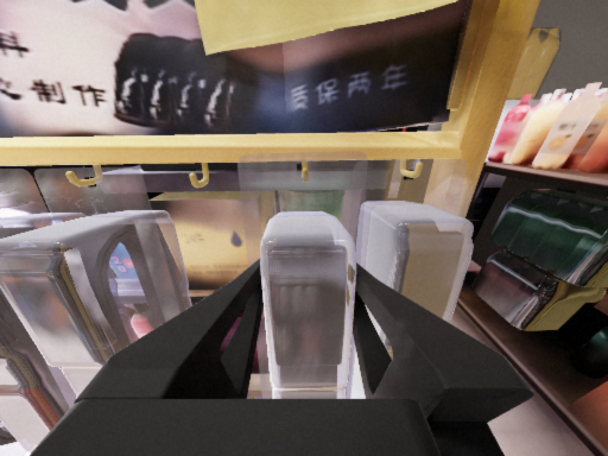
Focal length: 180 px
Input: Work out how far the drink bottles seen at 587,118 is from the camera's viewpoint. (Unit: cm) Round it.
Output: It's about 66cm away.
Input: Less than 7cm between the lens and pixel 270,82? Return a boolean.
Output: false
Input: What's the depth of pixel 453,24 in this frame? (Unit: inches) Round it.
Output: Maybe 5in.
